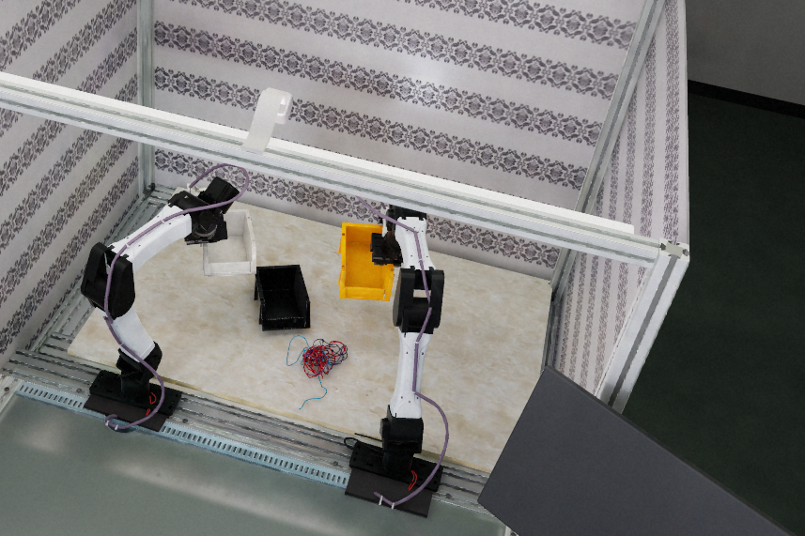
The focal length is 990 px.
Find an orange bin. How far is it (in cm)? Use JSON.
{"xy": [351, 281], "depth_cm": 238.7}
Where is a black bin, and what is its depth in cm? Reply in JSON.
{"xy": [276, 288], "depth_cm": 257.5}
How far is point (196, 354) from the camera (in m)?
2.377
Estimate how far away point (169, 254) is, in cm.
264.3
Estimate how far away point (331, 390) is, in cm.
233.4
